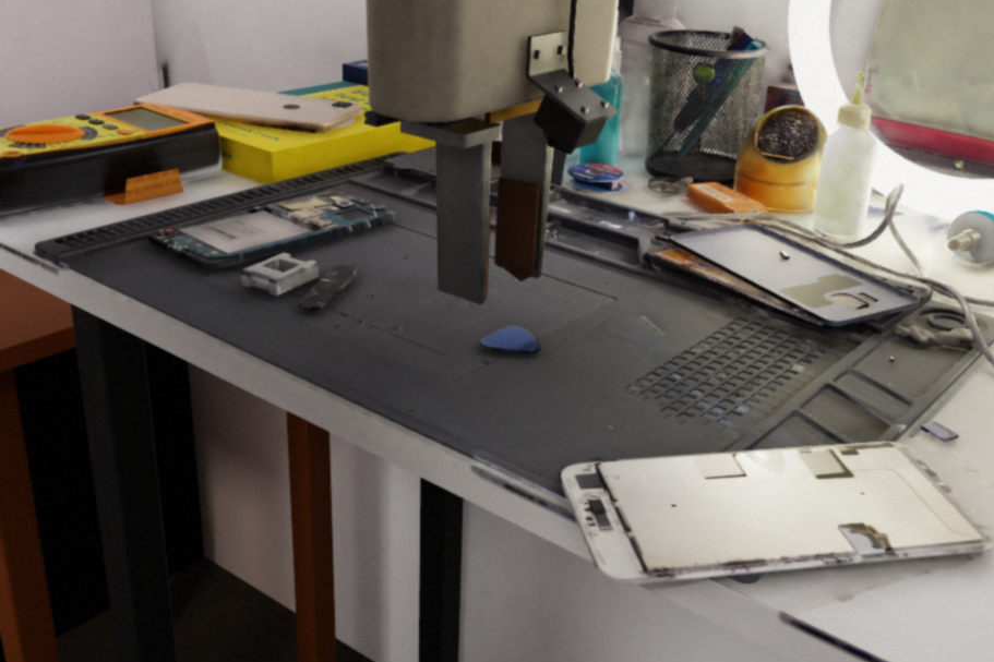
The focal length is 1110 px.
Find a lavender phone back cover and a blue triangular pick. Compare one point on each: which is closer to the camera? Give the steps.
Lavender phone back cover: pixel (819, 272), depth ≈ 64.7 cm
Blue triangular pick: pixel (527, 341), depth ≈ 56.1 cm
Compare the depths: 56.1 < 64.7
Closer: blue triangular pick
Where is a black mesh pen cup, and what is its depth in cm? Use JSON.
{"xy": [714, 173], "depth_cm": 86.8}
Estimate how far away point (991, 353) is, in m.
0.574
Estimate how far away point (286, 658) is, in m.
1.485
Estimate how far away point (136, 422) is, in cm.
85.7
